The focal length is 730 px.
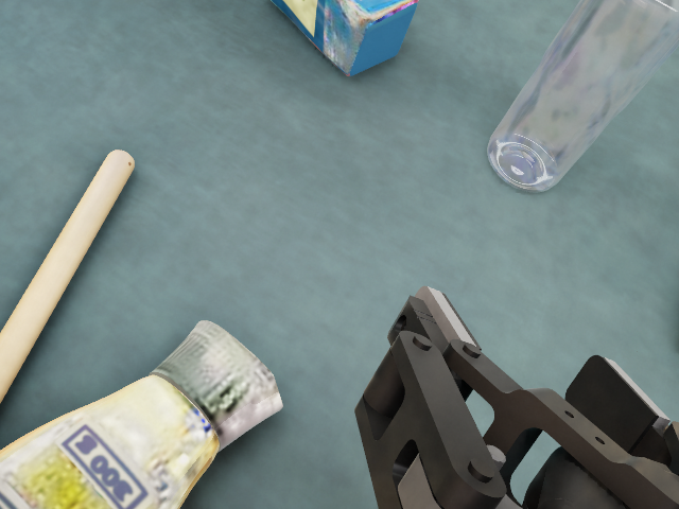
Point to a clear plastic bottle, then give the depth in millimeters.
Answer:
[597, 33], 379 millimeters

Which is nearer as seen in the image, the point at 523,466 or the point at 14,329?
the point at 14,329

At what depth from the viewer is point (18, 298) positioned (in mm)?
359

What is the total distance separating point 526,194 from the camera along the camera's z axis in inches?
19.07

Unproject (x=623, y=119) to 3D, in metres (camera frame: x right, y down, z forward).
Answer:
(0.215, -0.102, 0.551)

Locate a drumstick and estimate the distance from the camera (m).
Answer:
[72, 239], 0.365 m

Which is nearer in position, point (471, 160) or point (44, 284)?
point (44, 284)

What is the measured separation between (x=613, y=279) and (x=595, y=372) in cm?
23.1

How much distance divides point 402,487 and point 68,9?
41.8 cm

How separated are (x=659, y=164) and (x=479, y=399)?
25.6cm

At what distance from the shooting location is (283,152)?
1.473ft

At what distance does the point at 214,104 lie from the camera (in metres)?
0.454

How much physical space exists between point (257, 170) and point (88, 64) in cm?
12.3

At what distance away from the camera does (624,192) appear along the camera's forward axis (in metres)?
0.510

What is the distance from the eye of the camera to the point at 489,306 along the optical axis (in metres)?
0.430

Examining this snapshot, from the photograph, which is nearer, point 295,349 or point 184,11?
point 295,349

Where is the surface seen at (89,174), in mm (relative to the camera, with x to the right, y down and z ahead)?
(-139, -44, 405)

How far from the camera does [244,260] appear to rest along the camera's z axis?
40.3 centimetres

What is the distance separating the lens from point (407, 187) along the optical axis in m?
0.461
